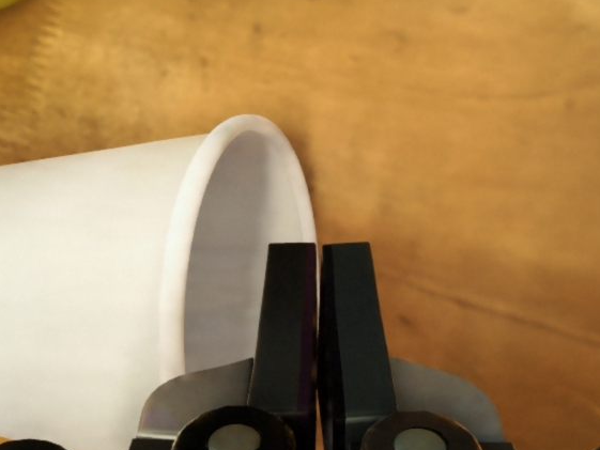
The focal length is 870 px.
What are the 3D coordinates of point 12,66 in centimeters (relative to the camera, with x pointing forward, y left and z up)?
(25.6, 8.5, 4.7)

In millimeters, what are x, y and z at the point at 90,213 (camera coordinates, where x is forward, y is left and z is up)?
(177, 43, 2)

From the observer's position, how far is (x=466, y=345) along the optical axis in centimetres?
23.4

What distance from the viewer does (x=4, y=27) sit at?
0.256 metres

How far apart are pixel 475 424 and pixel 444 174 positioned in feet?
0.469

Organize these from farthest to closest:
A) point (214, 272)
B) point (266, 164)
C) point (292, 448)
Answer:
1. point (214, 272)
2. point (266, 164)
3. point (292, 448)

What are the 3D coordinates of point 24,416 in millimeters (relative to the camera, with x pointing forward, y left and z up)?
(186, 59, -41)

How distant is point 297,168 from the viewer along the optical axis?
8.79 inches

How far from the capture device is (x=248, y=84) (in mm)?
242

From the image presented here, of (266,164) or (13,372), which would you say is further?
(266,164)

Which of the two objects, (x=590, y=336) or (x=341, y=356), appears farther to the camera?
(x=590, y=336)

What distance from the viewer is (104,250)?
0.171m

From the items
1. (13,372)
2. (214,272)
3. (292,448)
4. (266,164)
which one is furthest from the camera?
(214,272)

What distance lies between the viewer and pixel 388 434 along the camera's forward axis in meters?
0.085

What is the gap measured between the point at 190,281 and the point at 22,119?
70 millimetres

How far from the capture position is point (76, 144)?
0.253 m

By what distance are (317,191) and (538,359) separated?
74mm

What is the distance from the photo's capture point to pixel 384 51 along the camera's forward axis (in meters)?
0.234

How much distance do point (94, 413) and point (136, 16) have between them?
4.78 inches

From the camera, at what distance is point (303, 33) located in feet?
0.780

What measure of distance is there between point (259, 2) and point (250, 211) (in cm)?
5.8

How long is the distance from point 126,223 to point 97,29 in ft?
0.324

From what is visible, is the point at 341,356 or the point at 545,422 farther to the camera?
the point at 545,422
